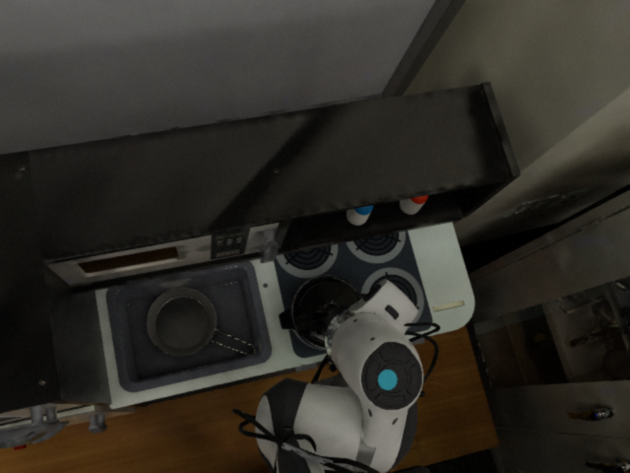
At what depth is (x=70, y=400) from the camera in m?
0.728

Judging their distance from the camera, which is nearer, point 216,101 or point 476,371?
point 216,101

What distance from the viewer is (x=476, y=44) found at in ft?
4.418

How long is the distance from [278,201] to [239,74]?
490 millimetres

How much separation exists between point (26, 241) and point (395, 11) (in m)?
0.728

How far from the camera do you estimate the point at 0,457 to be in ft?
4.726

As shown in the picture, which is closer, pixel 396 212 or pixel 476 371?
pixel 396 212

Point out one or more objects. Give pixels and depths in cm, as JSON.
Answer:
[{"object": "metal pan", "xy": [184, 318], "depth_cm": 113.6}]

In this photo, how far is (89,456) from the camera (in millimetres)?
1468

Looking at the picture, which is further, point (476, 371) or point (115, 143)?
point (476, 371)

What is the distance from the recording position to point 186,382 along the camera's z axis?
1040 millimetres

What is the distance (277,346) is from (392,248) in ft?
0.919

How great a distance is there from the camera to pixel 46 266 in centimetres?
73.5

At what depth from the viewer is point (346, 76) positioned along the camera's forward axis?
127.9cm

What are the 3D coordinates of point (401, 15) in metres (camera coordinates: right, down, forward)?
(0.153, -0.394, 1.108)

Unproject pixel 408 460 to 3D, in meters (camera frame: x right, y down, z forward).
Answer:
(0.235, 0.567, 1.574)

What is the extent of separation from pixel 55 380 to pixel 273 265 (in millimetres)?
504

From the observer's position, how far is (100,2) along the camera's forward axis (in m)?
0.879
